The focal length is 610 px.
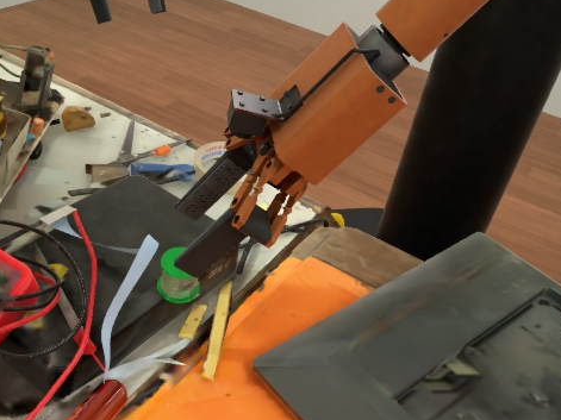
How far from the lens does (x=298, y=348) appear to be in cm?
49.0

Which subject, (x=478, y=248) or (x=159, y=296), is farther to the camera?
(x=478, y=248)

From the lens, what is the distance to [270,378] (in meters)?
0.472

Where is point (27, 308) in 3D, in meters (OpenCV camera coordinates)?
(-0.177, 0.069, 0.428)

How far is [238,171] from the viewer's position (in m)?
0.477

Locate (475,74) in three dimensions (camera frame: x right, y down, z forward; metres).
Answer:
(0.238, -0.166, 0.736)

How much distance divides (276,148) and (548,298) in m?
0.338

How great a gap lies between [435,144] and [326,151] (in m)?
0.461

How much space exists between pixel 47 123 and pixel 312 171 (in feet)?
1.389

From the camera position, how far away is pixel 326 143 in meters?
0.385

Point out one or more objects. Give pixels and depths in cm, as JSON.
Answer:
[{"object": "long yellow strip", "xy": [225, 307], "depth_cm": 54.0}, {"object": "short yellow strip", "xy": [189, 334], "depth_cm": 50.8}, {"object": "red handled screwdriver", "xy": [92, 415], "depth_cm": 41.9}]

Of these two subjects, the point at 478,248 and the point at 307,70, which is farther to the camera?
the point at 478,248

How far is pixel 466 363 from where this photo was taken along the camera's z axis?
49.5 centimetres

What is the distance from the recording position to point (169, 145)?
0.733 metres

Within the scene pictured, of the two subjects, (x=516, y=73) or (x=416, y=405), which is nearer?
(x=416, y=405)

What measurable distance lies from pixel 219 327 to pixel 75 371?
130mm

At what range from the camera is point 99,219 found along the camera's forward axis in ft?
1.813

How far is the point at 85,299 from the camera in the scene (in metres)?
0.439
